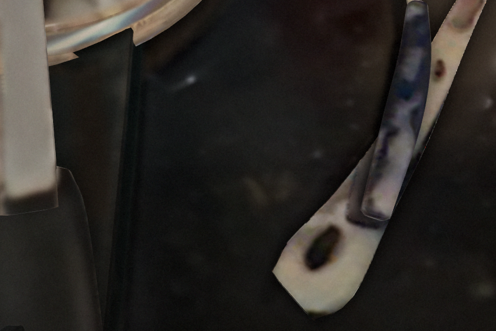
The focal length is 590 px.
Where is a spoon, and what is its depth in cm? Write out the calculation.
Location: (336, 275)
Endpoints: (320, 207), (374, 254)
Size in pixels = √((374 − 320)² + (254 − 207)²) = 72 px
True size ≈ 2.7 cm
Distance = focal length × true size / size in pixels = 590 × 2.7 / 72 = 22.1 cm
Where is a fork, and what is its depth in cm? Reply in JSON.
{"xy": [392, 134], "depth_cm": 23.3}
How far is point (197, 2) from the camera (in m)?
0.264
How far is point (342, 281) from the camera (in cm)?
22.5
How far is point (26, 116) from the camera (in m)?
0.183
